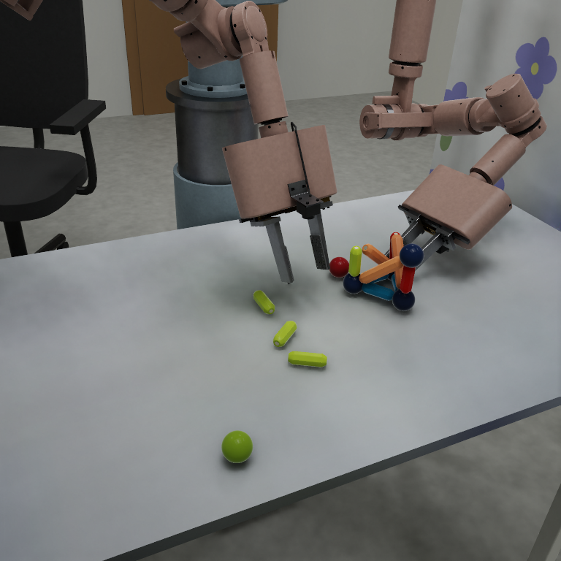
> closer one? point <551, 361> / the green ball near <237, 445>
the green ball near <237, 445>
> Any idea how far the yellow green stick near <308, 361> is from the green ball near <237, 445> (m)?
0.182 metres
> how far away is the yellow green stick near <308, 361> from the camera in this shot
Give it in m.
0.775 metres
